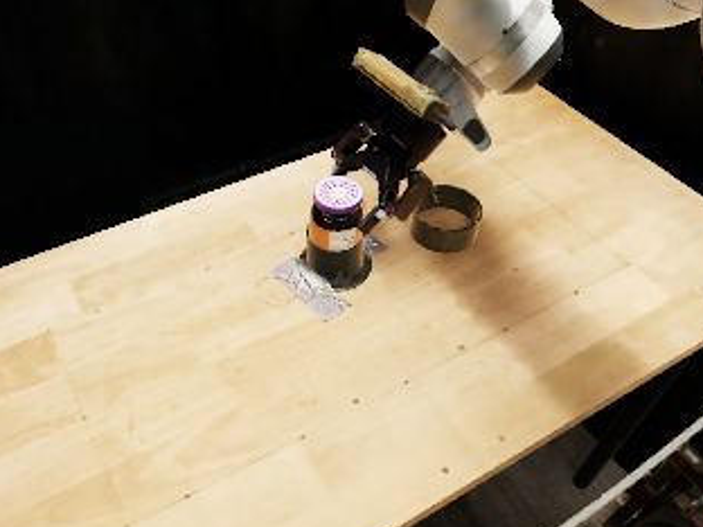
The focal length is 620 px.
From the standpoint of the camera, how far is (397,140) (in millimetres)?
791

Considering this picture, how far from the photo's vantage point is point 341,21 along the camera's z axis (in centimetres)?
119.8

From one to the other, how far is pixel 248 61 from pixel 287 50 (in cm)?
7.3

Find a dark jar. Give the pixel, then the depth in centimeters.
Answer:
(343, 226), 80.5 centimeters

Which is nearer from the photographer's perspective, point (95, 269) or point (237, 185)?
point (95, 269)

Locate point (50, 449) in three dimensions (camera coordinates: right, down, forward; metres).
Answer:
(-0.350, 0.216, 0.690)

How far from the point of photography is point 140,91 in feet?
3.472

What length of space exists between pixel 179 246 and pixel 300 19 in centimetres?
48.7

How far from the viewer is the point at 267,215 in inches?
38.25

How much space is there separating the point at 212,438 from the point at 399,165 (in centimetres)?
40.1

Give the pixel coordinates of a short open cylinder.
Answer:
[431, 235]

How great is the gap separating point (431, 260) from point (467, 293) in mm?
77

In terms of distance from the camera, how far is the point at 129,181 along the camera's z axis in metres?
1.180

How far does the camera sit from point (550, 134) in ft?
3.730

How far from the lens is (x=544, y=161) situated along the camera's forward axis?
1084mm

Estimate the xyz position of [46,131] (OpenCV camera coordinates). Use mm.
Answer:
(-519, -219, 1042)

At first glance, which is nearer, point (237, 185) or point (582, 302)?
point (582, 302)

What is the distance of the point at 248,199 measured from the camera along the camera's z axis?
0.995m
